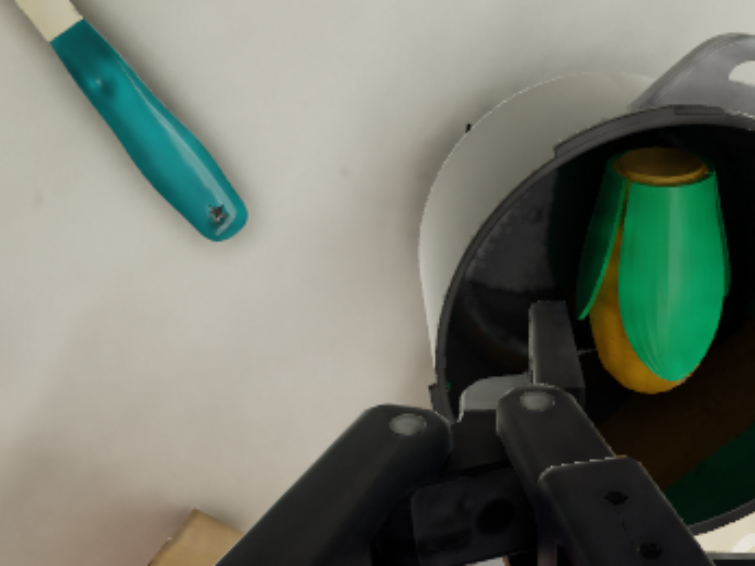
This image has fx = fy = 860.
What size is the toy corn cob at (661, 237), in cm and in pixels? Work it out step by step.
Real size ≈ 7.4 cm
Edge pixels: (631, 389), (679, 150)
Size in the image = √((679 − 631)² + (389 − 150)²) = 244 px
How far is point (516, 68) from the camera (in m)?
0.267
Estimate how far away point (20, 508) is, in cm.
28.4
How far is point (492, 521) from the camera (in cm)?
11.9
